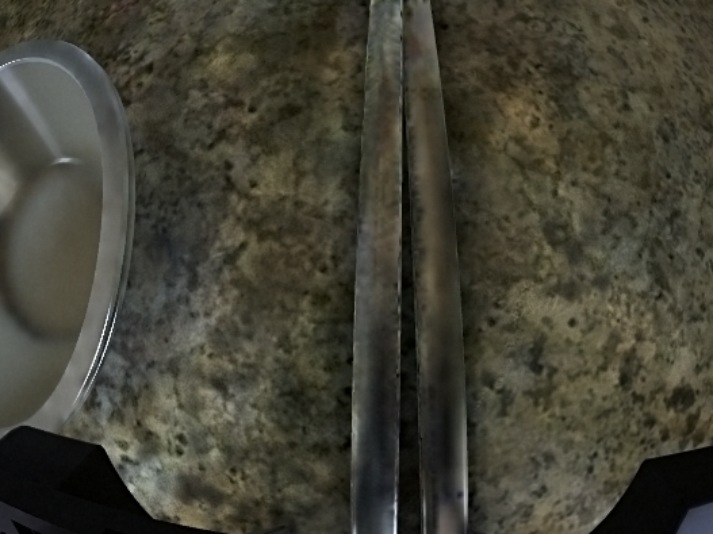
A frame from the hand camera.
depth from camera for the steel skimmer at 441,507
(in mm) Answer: 123
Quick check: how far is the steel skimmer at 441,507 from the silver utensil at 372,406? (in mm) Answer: 44
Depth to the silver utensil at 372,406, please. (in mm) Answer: 125
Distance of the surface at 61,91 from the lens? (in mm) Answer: 115
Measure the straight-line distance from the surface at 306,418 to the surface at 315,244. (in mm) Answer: 61
